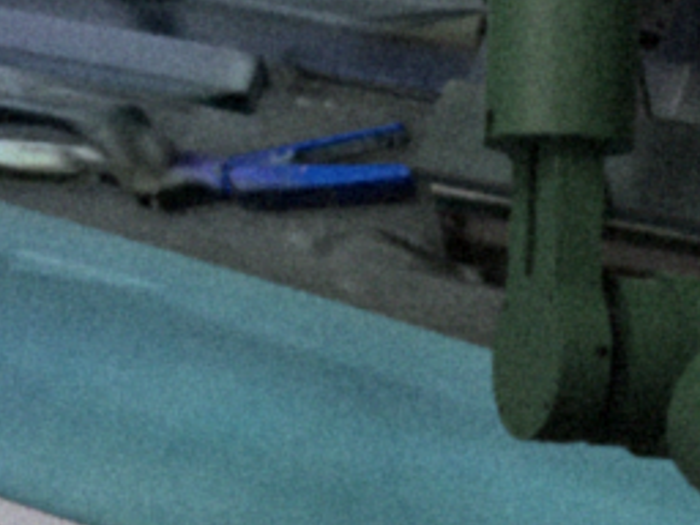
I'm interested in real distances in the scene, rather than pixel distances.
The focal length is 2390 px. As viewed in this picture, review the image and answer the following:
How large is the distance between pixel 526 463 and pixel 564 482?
0.077ft

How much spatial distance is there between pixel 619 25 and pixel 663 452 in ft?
0.56

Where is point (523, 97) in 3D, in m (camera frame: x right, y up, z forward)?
(0.069, 0.065, 0.942)

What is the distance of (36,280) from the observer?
54.15 inches

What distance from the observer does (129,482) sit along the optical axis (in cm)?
131.5

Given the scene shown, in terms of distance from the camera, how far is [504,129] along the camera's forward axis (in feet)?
3.10

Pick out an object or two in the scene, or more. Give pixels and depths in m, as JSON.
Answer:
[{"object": "hand shears", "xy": [140, 168], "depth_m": 1.469}]

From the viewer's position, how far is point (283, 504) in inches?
50.76

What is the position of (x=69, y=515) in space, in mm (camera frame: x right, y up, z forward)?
(-151, -137, 1311)

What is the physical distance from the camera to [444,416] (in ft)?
4.20

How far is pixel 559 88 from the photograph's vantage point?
36.91 inches

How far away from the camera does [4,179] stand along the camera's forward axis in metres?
1.49

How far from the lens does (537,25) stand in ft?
3.09

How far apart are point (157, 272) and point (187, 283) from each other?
0.02 m

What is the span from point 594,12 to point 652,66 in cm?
44.9
